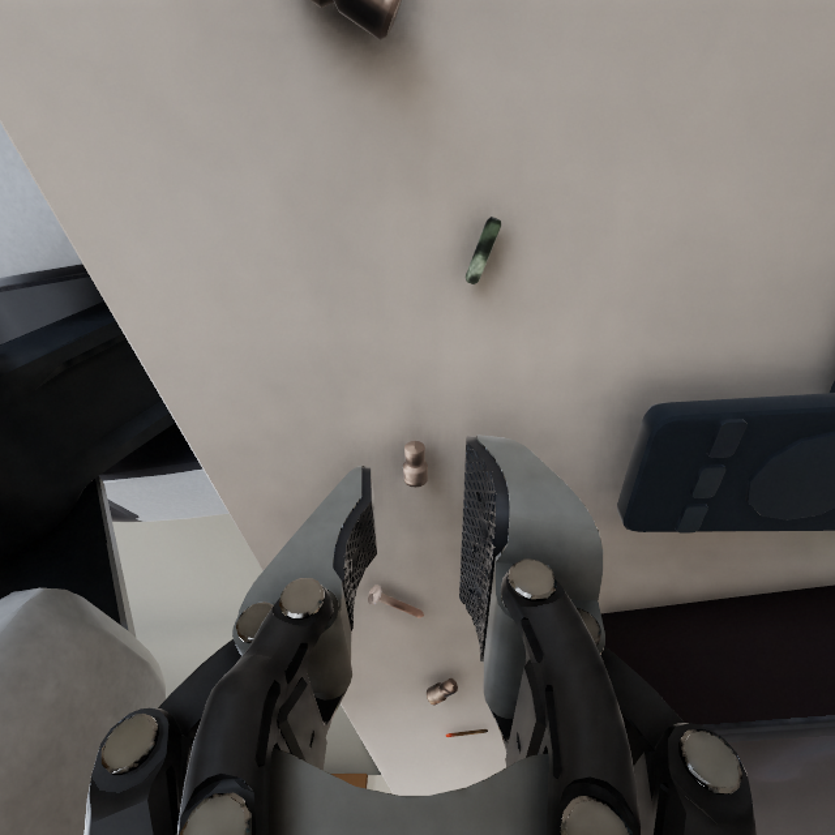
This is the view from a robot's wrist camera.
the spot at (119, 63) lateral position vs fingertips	Left 2 inches.
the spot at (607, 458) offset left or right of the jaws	Right 2 inches.
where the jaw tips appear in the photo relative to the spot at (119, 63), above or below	Below.
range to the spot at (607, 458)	6 inches.
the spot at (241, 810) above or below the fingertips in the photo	Below.
